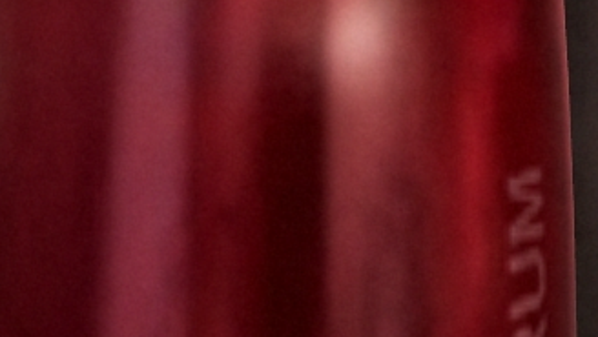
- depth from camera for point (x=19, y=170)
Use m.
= 0.078
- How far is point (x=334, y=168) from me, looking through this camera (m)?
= 0.074
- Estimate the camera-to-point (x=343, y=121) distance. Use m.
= 0.074
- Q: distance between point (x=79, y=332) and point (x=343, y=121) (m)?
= 0.016
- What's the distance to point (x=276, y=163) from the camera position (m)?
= 0.073
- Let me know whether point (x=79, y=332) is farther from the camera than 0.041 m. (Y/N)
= Y
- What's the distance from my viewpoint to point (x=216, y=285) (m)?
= 0.073
